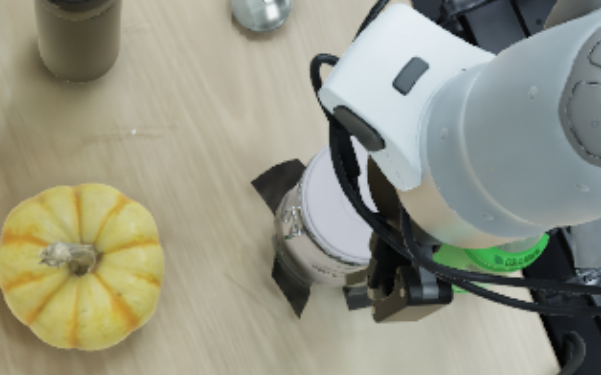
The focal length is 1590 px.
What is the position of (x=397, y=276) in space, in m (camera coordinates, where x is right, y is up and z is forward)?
(0.054, -0.050, 0.887)

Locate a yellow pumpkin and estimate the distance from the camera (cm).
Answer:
[71, 280], 115.8 cm

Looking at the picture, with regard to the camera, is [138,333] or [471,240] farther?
[138,333]

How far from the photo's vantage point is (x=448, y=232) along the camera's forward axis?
791 mm

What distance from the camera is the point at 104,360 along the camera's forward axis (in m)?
1.215

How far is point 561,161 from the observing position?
2.191 feet

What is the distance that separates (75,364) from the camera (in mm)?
1212

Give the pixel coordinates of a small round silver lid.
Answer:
(261, 10)

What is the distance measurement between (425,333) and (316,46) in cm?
24.6

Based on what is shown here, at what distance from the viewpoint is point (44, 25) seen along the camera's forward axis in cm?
112.8

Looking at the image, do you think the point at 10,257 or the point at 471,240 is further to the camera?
the point at 10,257

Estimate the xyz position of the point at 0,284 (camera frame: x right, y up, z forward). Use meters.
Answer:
(-0.224, -0.072, 1.172)

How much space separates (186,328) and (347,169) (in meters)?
0.418

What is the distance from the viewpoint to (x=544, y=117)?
0.666 meters

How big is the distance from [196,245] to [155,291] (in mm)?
74

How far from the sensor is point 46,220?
116.1 cm

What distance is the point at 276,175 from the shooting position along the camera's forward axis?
4.128 feet

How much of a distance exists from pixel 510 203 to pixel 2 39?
63.9 centimetres
